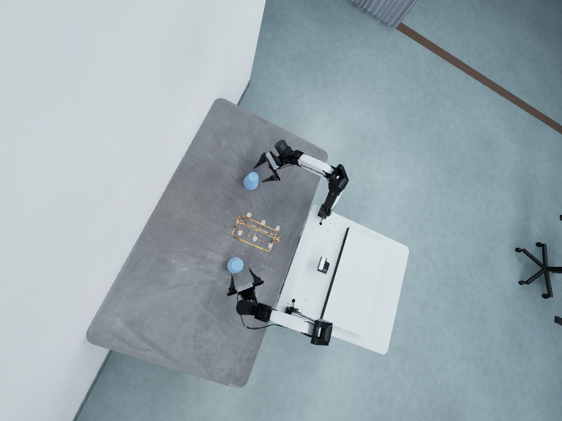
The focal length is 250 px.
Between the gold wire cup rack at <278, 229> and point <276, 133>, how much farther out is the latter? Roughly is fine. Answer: 0.3 m
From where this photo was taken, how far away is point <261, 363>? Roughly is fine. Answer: 1.9 m
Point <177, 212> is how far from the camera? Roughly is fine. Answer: 1.3 m
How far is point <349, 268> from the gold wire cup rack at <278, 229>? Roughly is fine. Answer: 0.5 m
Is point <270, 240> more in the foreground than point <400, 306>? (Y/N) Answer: Y
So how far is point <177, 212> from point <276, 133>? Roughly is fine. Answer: 0.7 m
